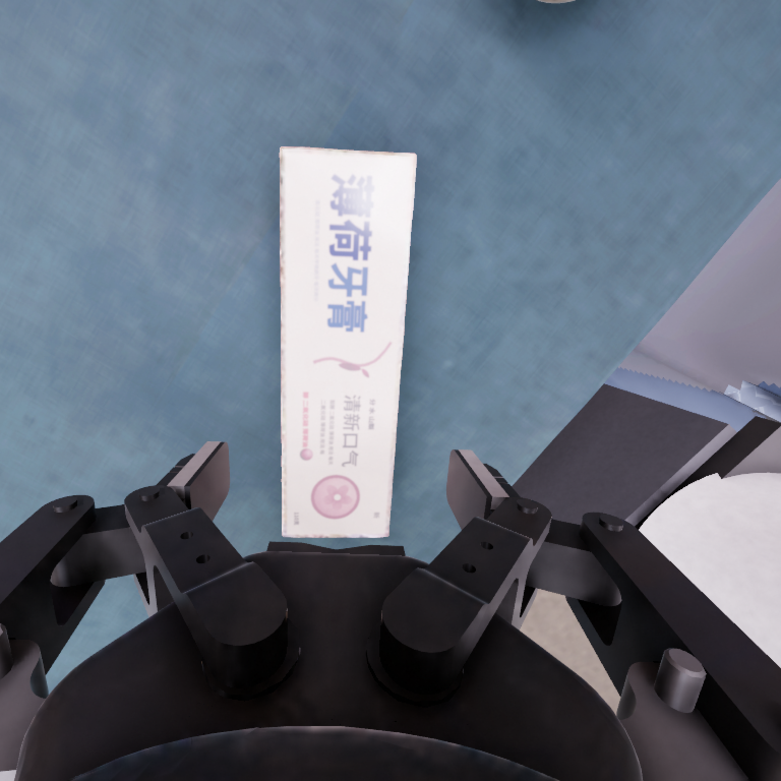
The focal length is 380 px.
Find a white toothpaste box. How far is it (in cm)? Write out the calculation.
Position in the image: (326, 480)
Opposite edges: (348, 150), (348, 537)
Size in the image = 537 − 150 = 387 px
Real size ≈ 19.2 cm
Depth = focal length × real size / size in the image = 380 × 19.2 / 387 = 18.9 cm
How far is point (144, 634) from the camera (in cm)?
6.2
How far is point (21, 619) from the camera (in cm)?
7.1
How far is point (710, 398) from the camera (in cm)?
40.3
